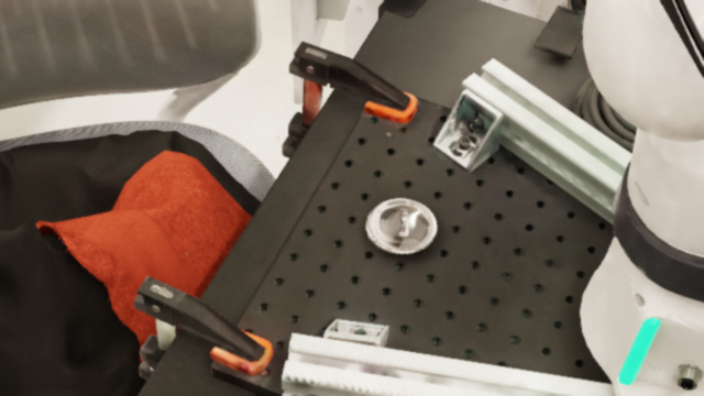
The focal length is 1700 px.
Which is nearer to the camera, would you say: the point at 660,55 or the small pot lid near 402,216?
The point at 660,55
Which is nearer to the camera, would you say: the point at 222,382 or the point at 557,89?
The point at 222,382
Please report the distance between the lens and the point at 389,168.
Around 4.4 ft
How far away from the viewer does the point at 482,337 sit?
Around 4.1 ft
